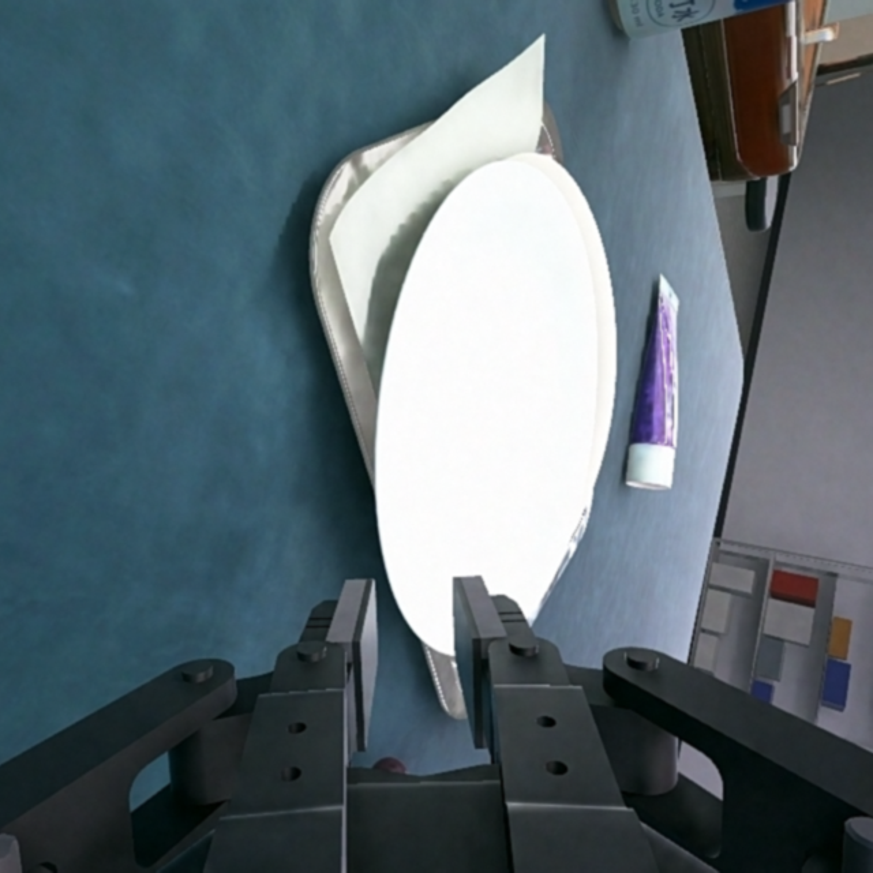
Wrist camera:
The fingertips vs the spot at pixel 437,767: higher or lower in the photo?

higher

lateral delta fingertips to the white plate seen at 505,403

right 44 mm

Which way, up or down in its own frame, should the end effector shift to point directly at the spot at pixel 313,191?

up

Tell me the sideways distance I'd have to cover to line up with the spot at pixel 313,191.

left 32 mm

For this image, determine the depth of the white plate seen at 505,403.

290 mm

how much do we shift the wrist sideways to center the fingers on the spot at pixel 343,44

left 23 mm

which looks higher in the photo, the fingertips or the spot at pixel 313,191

the spot at pixel 313,191

